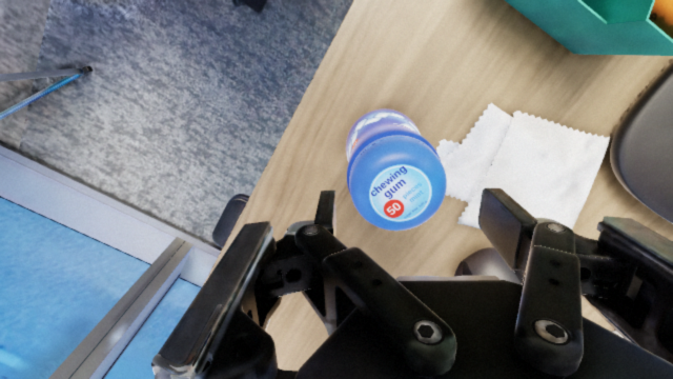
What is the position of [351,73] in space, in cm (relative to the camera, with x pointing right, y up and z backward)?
(1.2, 8.8, -24.3)

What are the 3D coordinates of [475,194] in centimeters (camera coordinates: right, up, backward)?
(11.8, -0.4, -27.2)

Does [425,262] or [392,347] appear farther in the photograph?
[425,262]

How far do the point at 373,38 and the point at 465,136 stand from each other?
0.346ft

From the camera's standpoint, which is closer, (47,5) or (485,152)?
(485,152)

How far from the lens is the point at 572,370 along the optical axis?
0.206ft

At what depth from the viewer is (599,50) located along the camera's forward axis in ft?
0.663

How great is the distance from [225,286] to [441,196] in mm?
125

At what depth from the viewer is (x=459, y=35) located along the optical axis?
0.230 metres

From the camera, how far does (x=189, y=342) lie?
6.6 centimetres

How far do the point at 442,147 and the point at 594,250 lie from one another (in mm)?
164

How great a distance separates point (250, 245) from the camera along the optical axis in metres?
0.100

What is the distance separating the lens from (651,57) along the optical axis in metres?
0.232

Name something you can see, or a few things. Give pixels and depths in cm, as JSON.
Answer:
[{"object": "blue gum bottle", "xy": [357, 138], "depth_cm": 21.8}]

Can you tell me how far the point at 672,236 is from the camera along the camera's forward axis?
0.949 ft

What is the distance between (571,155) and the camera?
0.250m

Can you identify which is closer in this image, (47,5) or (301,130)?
(301,130)
